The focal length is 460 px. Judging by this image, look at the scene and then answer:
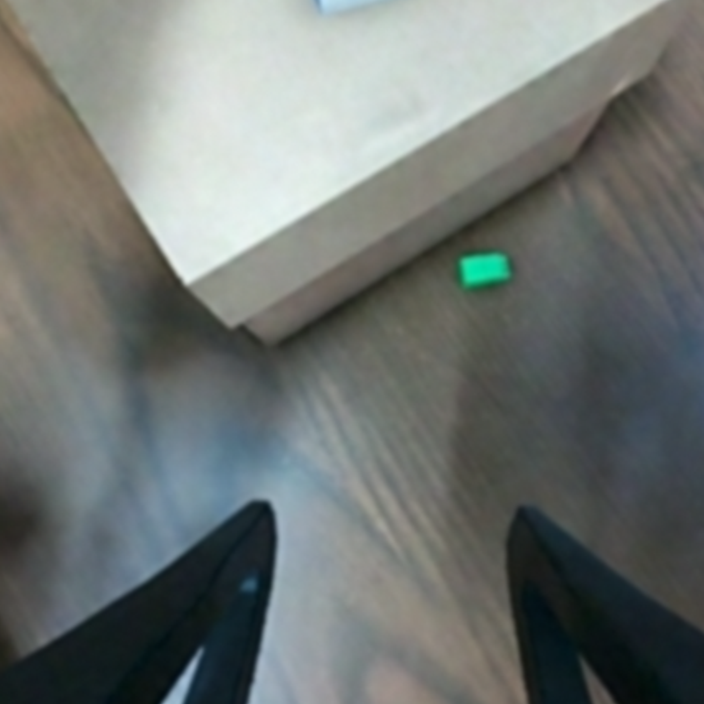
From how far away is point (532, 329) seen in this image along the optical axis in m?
0.23

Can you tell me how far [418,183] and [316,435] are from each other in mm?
126

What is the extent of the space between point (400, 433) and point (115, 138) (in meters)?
0.16

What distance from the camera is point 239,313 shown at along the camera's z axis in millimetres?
173

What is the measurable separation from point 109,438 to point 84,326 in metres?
0.06

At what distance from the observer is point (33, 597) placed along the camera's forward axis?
22.2 cm

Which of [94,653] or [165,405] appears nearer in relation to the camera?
[94,653]

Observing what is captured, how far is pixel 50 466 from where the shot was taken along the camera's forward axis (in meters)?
0.24

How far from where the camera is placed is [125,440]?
0.24 m

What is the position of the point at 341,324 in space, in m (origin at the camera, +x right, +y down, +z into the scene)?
(-0.003, -0.011, 0.242)

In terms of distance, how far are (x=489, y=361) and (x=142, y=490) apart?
18.3 centimetres

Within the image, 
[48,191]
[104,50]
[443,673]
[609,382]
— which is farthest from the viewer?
[48,191]

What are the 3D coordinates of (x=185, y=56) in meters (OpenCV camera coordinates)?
(-0.050, -0.089, 0.159)

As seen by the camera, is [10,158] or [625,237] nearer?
[625,237]

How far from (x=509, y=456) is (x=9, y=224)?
0.28 m

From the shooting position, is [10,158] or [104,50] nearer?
[104,50]

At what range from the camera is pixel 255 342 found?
243 millimetres

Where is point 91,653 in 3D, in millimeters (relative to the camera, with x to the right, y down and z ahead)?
(-27, 32, 48)

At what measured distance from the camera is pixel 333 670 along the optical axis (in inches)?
8.06

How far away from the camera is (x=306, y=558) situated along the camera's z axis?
21.7cm

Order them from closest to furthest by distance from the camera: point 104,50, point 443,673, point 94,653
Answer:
point 94,653 < point 104,50 < point 443,673

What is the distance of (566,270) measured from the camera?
24.0 centimetres

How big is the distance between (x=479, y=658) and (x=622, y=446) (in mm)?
125
